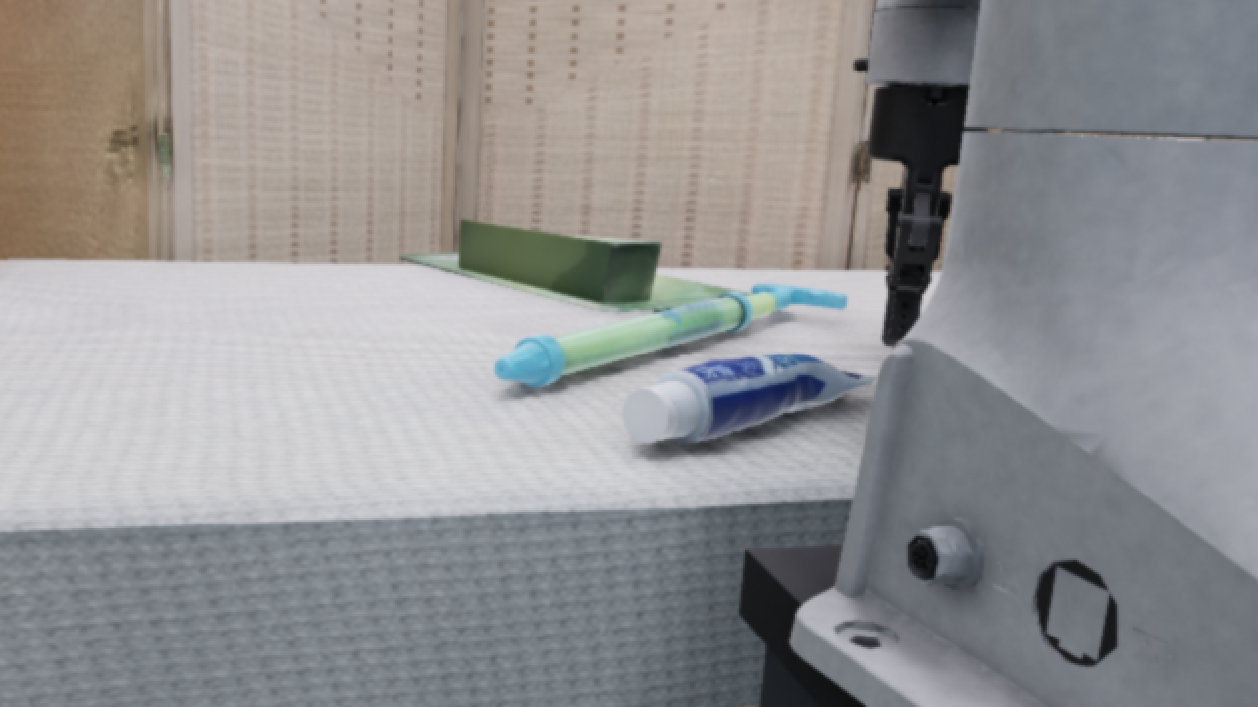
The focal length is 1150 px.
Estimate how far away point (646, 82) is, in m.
1.456
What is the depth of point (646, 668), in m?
0.505
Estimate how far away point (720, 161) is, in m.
1.423
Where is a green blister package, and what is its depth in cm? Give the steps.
Pixel: (623, 288)
Endpoints: (572, 303), (579, 236)
Size in pixels = √((579 − 572)² + (303 − 236)²) = 67 px
Actual size ≈ 5.8 cm
Distance from the camera = focal length × actual size ÷ size in pixels = 1150 × 5.8 ÷ 67 = 99.6 cm
